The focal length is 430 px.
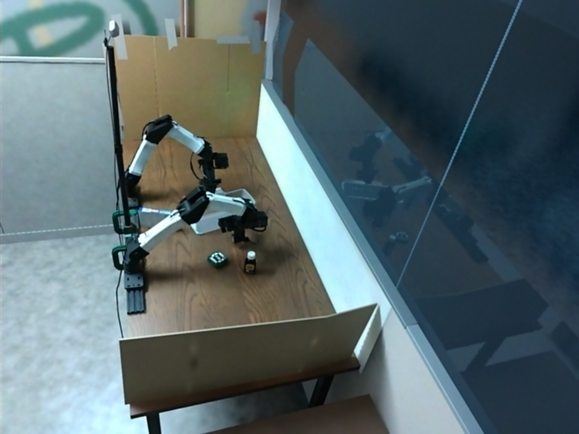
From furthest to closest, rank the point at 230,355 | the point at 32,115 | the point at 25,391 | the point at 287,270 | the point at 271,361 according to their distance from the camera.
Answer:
the point at 32,115
the point at 25,391
the point at 287,270
the point at 271,361
the point at 230,355

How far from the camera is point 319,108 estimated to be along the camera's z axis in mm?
1852

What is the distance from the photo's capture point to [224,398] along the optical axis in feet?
4.80

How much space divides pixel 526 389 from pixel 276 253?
1223mm

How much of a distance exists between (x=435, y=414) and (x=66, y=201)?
243.7cm

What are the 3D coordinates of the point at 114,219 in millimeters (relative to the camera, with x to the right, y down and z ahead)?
(-811, 9, 2014)

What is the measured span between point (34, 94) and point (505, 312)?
7.766ft

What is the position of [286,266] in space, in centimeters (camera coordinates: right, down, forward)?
(-1.5, 21.9, 194.0)

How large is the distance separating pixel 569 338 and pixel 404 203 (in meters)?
0.58

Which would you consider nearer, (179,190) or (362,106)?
(362,106)

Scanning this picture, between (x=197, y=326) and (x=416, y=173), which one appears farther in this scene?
(x=197, y=326)

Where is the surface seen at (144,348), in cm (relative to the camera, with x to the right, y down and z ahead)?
(-40.3, 36.6, 120.9)

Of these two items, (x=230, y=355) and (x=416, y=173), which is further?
(x=230, y=355)

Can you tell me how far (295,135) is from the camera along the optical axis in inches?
81.51

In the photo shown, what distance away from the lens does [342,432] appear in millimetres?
1408

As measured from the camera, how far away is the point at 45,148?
2.45 m

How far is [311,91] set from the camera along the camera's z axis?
1.92 m

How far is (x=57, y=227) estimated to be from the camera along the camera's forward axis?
2.81 meters

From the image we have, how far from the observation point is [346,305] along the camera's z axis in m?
1.68

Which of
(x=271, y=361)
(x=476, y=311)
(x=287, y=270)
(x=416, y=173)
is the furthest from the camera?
(x=287, y=270)

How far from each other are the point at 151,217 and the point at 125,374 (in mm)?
839

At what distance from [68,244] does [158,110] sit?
1.12m

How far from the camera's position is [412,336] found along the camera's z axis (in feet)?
4.12
